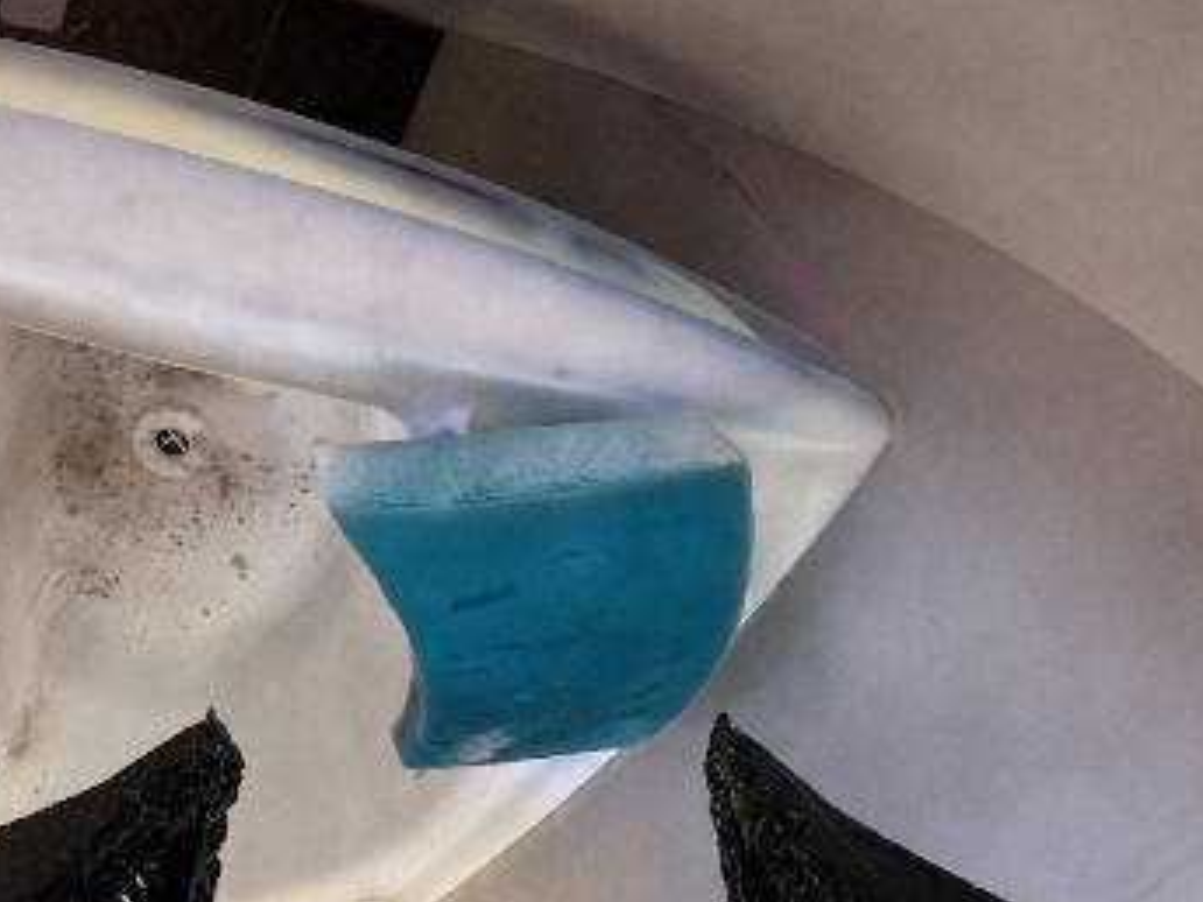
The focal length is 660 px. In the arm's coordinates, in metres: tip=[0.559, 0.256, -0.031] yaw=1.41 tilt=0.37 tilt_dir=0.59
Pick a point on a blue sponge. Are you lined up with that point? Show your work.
Blue sponge: pixel (627, 547)
Going straight down, the gripper lands at: (444, 664)
Error right in the picture ~ 0.036 m
Error up in the picture ~ 0.029 m
Picture right, in the arm's axes = (cos(yaw), sin(yaw)) = (cos(1.41), sin(1.41)) = (0.160, 0.987)
Picture up, in the arm's axes = (-sin(yaw), cos(yaw)) = (-0.987, 0.160)
Move = error right * picture right + error up * picture up = 0.036 * (0.160, 0.987) + 0.029 * (-0.987, 0.160) = (-0.023, 0.040) m
Goal = tip + move = (0.559, 0.256) + (-0.023, 0.040) = (0.536, 0.296) m
Length of the move = sqrt((-0.023)**2 + 0.040**2) = 0.046 m
Lined up (within 0.02 m)? 0.046 >= 0.02, so no
